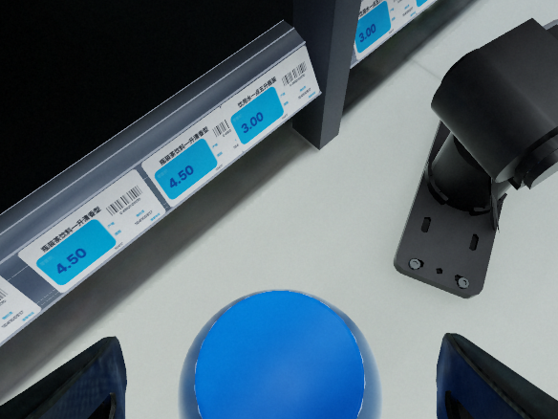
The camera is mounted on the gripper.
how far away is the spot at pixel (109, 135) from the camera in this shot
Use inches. 11.4
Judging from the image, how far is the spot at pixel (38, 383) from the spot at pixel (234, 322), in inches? 1.7
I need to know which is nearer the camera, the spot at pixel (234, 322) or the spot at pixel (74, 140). spot at pixel (234, 322)
